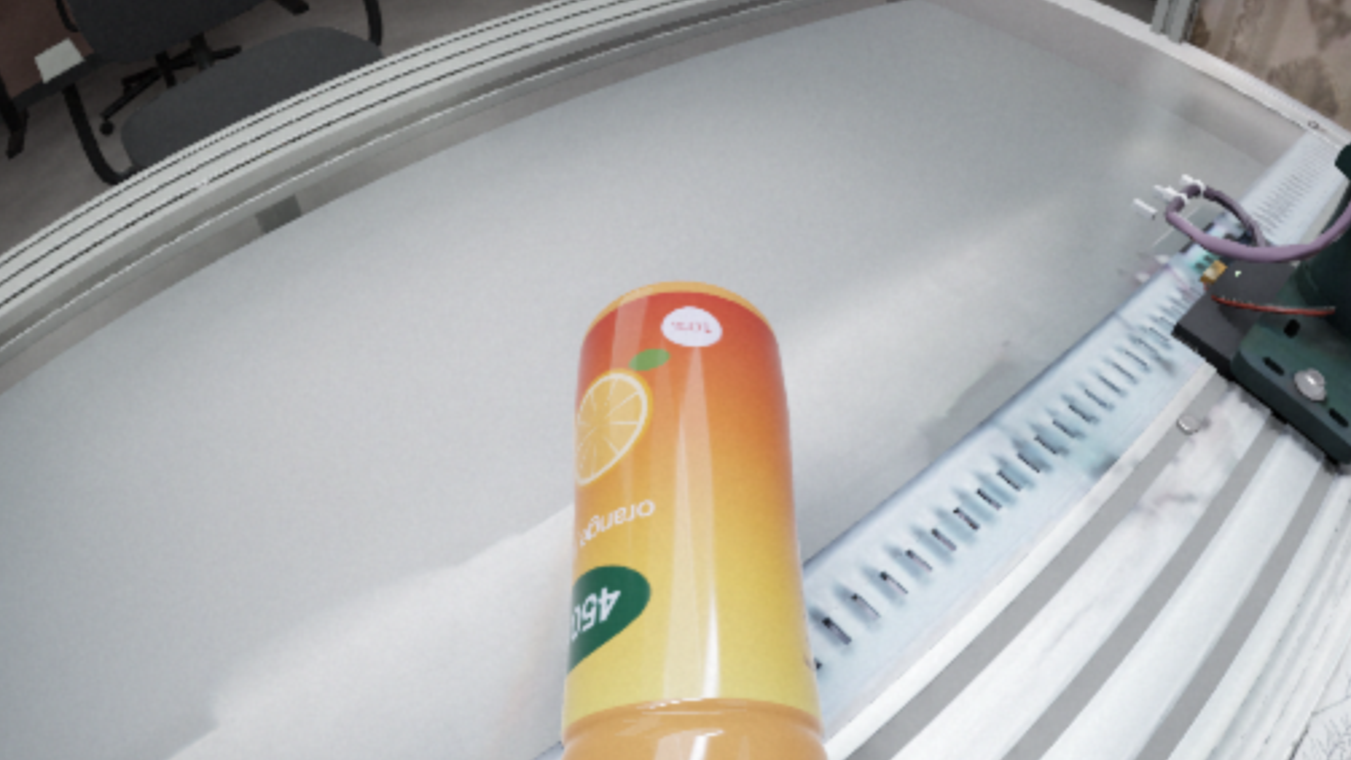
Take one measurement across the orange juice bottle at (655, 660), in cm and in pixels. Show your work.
Actual span ≈ 5.3 cm
Edges: (567, 660), (813, 660)
Span in the image = 813 - 567 = 246 px
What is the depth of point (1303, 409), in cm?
25.5
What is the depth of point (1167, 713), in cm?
20.0
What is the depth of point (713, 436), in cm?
18.9
